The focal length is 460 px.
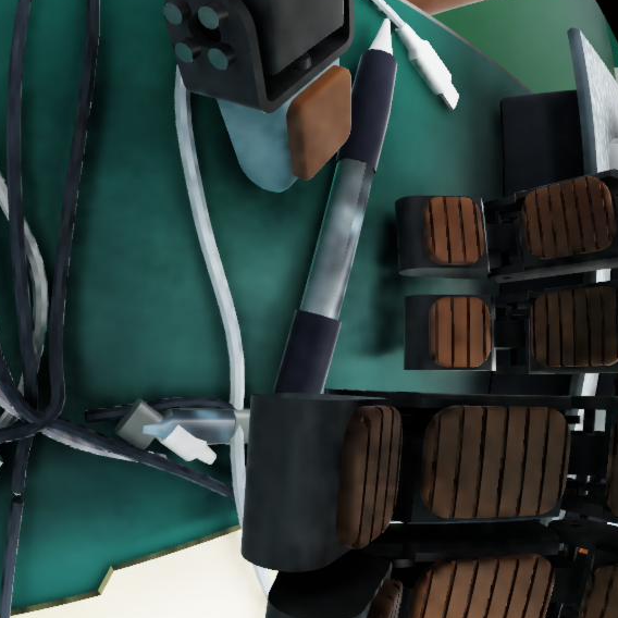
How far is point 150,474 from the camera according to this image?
0.088m

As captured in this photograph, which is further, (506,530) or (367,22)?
(367,22)

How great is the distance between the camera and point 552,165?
152mm

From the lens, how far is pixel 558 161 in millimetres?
149

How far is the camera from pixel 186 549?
0.093 m

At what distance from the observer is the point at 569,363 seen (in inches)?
3.77

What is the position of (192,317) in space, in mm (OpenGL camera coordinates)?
(-24, -2, -90)

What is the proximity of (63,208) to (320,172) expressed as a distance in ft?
0.204

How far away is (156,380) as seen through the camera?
87 millimetres

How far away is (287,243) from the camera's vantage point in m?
0.105

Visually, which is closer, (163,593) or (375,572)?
(375,572)

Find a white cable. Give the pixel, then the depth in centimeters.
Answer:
[182, 99], 7.9 centimeters

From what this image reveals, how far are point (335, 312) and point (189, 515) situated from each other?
57 mm

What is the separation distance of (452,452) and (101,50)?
92 millimetres

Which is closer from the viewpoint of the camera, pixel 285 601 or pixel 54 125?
pixel 285 601

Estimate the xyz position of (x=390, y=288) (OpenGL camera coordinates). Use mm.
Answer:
(23, 6, -131)

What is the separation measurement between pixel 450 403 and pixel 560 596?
0.153 feet

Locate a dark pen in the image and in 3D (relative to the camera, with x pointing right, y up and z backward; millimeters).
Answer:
(377, 110), at (18, 48, -105)

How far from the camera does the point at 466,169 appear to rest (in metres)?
0.155

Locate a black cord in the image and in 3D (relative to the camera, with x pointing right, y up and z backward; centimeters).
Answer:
[22,270], at (-4.5, 0.7, -6.3)
